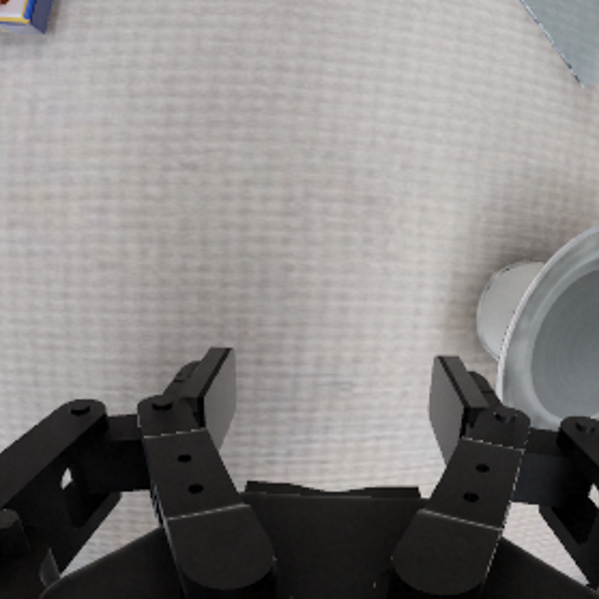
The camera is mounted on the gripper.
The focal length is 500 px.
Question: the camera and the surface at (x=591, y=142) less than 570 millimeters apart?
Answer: yes

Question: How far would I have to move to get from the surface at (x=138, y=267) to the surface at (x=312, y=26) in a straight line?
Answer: about 160 millimeters

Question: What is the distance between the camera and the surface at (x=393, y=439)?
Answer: about 315 millimeters

